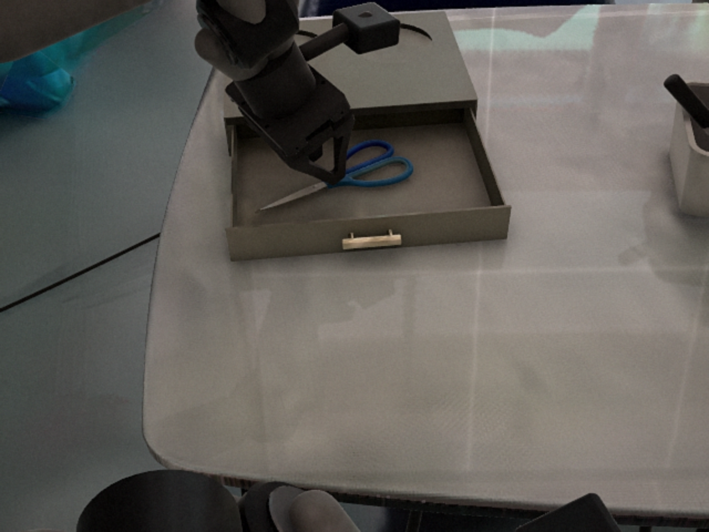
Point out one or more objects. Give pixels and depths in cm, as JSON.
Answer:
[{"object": "scissors", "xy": [376, 162], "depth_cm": 78.5}]

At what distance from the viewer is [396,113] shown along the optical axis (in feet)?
2.696

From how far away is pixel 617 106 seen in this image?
0.859m

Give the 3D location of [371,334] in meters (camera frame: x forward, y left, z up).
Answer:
(0.641, -0.013, -0.052)

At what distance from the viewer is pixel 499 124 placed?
0.840 meters

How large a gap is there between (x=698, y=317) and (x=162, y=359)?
410 millimetres

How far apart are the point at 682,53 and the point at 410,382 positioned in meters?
0.561

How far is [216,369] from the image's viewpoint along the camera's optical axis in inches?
24.35

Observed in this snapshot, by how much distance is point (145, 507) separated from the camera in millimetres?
303

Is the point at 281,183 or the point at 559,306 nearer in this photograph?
the point at 559,306

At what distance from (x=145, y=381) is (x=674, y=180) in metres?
0.500

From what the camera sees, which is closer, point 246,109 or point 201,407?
point 201,407

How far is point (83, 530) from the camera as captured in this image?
311 millimetres

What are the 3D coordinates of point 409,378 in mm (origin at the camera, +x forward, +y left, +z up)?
(609, -40, -82)

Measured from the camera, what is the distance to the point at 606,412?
58.4 centimetres

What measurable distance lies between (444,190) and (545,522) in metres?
0.432

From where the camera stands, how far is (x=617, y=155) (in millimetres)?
799

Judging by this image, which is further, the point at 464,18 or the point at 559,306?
the point at 464,18
